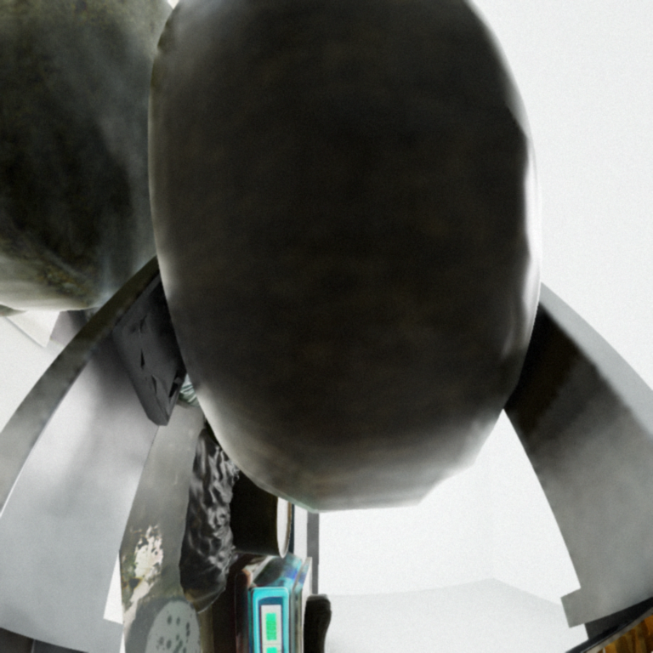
**What depth would a depth sensor at the camera report for the spot at pixel (218, 644) in cm? Return JSON.**
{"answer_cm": 38.9}

**From the dark tea cake at (376, 133), how far is the spot at pixel (244, 485) in cm? Return JSON.**
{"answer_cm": 66.3}

**How far is it from the spot at pixel (48, 334) over to the spot at pixel (35, 253) in cm? Return JSON.**
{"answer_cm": 17.5}

**please estimate depth for the dark tea cake at (376, 133)
In cm, please. Return JSON.**
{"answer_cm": 2.7}

**Find the distance between the spot at pixel (305, 231) and the camera. In cm, please. Return JSON.**
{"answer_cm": 3.0}

